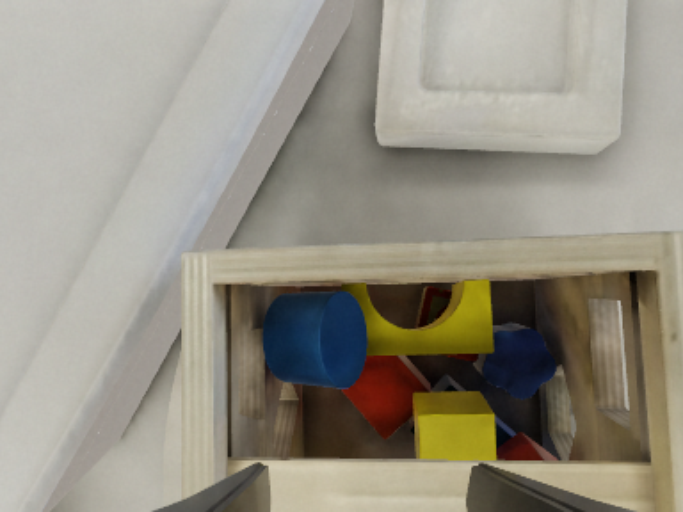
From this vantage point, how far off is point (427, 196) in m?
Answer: 0.289 m
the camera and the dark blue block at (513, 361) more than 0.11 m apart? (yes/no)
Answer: yes
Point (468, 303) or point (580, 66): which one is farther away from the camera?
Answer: point (580, 66)
